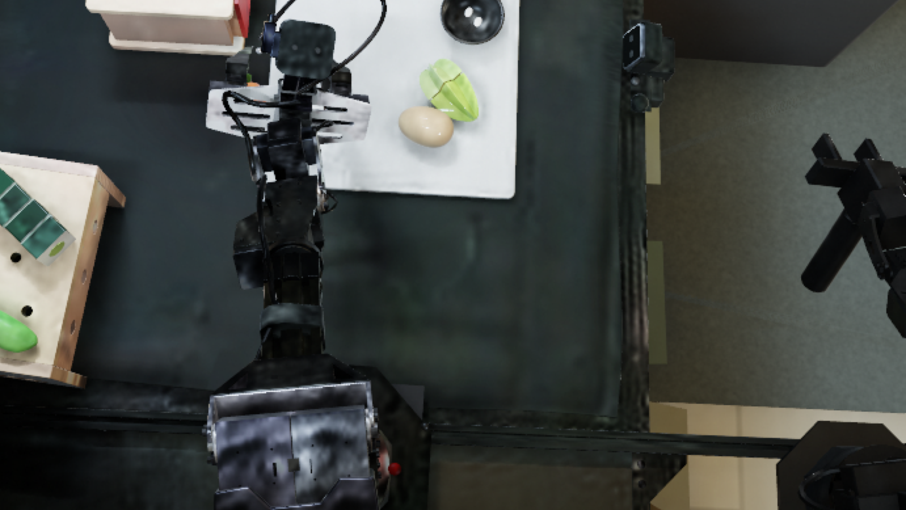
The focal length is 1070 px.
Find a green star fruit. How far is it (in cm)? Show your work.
Location: (445, 89)
Edges: (427, 67), (477, 117)
Apparent span = sqrt((477 - 427)^2 + (117 - 67)^2) = 71 px
True span: about 7.6 cm
Depth = focal length * true span / apparent span = 1070 * 7.6 / 71 = 114.5 cm
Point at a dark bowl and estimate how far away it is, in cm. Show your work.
Location: (466, 11)
Edges: (440, 14), (504, 14)
Apparent span = 504 - 440 = 64 px
True span: about 7.0 cm
Depth = focal length * true span / apparent span = 1070 * 7.0 / 64 = 117.0 cm
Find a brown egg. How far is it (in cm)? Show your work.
Location: (428, 121)
Edges: (398, 127), (453, 127)
Apparent span = 453 - 398 = 55 px
True span: about 5.8 cm
Depth = focal length * true span / apparent span = 1070 * 5.8 / 55 = 112.8 cm
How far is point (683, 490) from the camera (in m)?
1.816
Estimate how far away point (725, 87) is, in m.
2.016
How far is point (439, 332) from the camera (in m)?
1.127
